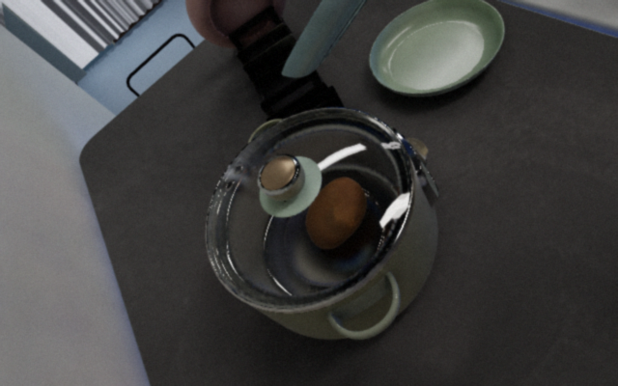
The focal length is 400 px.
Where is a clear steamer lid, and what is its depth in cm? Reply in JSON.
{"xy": [327, 189], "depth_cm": 37.9}
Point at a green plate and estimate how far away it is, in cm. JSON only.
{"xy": [469, 35], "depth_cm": 60.5}
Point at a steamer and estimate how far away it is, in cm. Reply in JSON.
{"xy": [339, 317], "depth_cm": 37.2}
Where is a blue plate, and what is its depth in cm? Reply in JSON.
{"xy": [306, 57], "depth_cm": 38.2}
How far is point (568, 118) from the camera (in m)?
0.48
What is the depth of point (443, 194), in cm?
50.1
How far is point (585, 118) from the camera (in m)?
0.47
